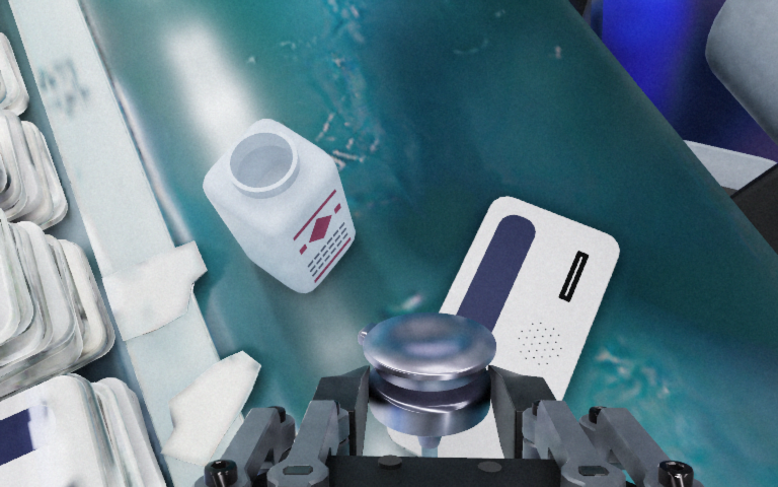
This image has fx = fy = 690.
Question: by how far is the white paper scrap located at (x=196, y=433) above or below the gripper axis in the wrist cam image
A rough figure will do. Reply in plain English.
Answer: Just 3 inches down.

Question: Quick one: lateral offset from the jaws to the white rail located at (x=105, y=170)? A rough figure will do. Reply in plain English.
Answer: Approximately 8 inches left.

Question: How far forward along the gripper's pointing direction does the white paper scrap located at (x=196, y=433) sit relative to the gripper's fingertips? A rough figure will do. Reply in plain English.
Answer: Looks like 5 inches.

Question: Along the gripper's forward direction, how far do the fingertips have left to the white rail located at (x=105, y=170)? A rough figure will do. Reply in plain English.
Answer: The white rail located at (x=105, y=170) is 8 inches ahead.

Question: Is 10 inches more than the distance from the fingertips to the white case located at (x=147, y=456)? Reply YES or NO.
Answer: YES

Question: Does the white paper scrap located at (x=196, y=433) lie on the left-hand or right-hand side of the gripper? Reply in plain English.
Answer: Confirmed: left.

